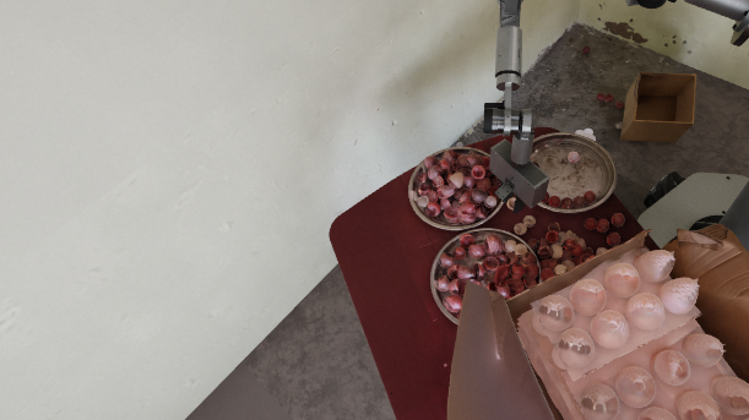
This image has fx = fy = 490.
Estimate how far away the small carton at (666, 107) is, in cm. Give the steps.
Actual size ≈ 30.5 cm
Edge pixels: (625, 105), (694, 109)
Size in pixels = √((694 − 625)² + (109 − 105)²) = 69 px
Depth = focal length × actual size ÷ size in pixels = 490 × 30.5 ÷ 69 = 216.6 cm
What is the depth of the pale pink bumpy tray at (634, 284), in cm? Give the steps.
Actual size ≈ 16.7 cm
Edge pixels: (600, 264), (642, 345)
Size in pixels = √((642 − 600)² + (345 − 264)²) = 91 px
Depth = focal length × actual size ÷ size in pixels = 490 × 16.7 ÷ 91 = 89.9 cm
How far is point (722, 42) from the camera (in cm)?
226.7
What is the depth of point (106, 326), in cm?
131.1
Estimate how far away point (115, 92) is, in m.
1.04
